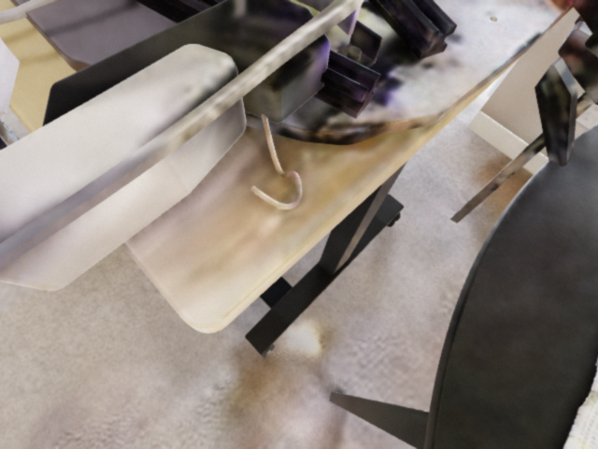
Q1. Distance, point column 381, row 304 to point column 508, row 325? [centimeters] Roughly is fine. Answer in a sentence.
A1. I'd say 79 cm.

Q2. how far point column 115, row 7 from point column 21, row 266
[centimeters] Roughly is fine. Tell me briefly.
A2. Straight line: 20 cm.

Q3. Check: point column 381, row 304 nearer than 49 cm to camera?
A3. No.

Q4. Can you tell how far point column 21, row 266 is from the camera? [centimeters] Roughly is fine. Answer in a sentence.
A4. The camera is 14 cm from point column 21, row 266.

Q5. What's the camera's distance to point column 586, row 222? [centimeters] Roughly is fine. Answer in a sentence.
A5. The camera is 35 cm from point column 586, row 222.

Q6. What is the distance between the camera and point column 127, row 109? [centimeters] Roughly is fine. Tell me briefly.
A6. 15 cm.

Q7. How far is it from point column 127, row 109 over to point column 586, row 222? [centimeters] Roughly is fine. Tell me briefly.
A7. Approximately 40 cm.

